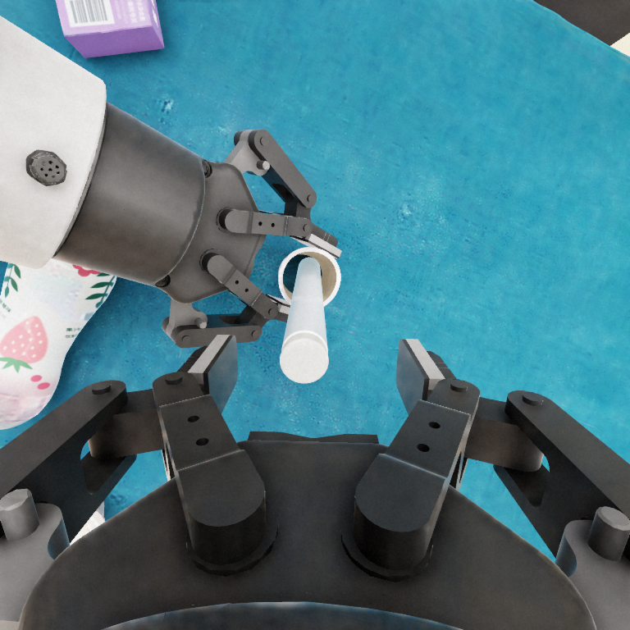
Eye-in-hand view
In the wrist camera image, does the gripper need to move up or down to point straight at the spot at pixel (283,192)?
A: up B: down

A

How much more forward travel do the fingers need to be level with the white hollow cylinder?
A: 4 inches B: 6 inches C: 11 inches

B

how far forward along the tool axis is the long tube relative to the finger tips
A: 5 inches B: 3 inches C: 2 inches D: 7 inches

A

